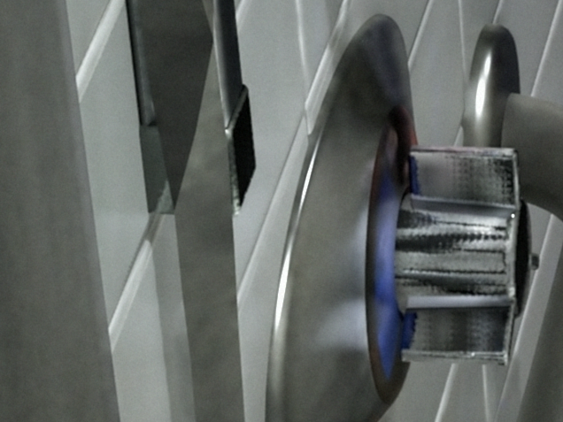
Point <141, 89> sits 1.14 m from the camera.
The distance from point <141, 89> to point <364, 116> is 0.24 m.
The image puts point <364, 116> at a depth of 1.37 m.
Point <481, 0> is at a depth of 1.63 m.
